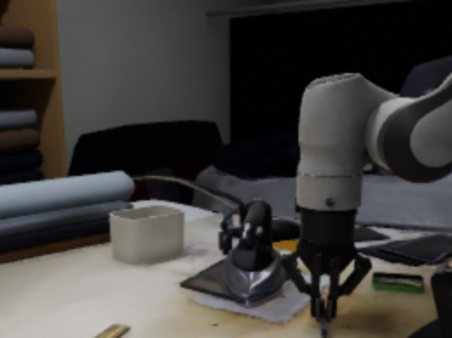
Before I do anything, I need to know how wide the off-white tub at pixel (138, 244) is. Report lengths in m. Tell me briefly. The off-white tub at pixel (138, 244) is approximately 0.16 meters in width.
